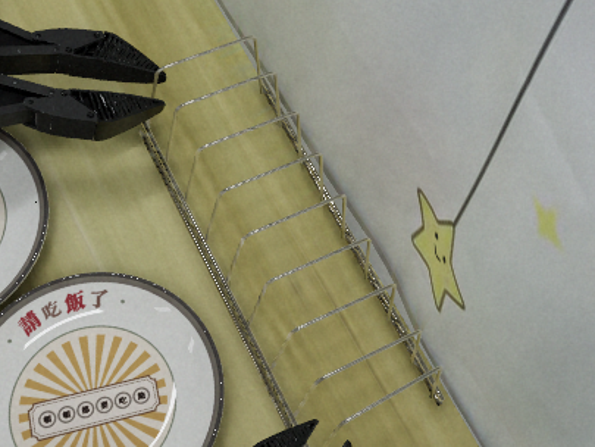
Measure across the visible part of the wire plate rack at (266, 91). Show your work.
True size: about 11.2 cm
Opposite edges: (211, 280), (345, 213)
Size in the image = sqrt((345 - 211)^2 + (280 - 213)^2) = 150 px
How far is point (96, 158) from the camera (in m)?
0.834
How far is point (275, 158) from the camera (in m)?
0.861
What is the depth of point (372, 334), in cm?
80.3
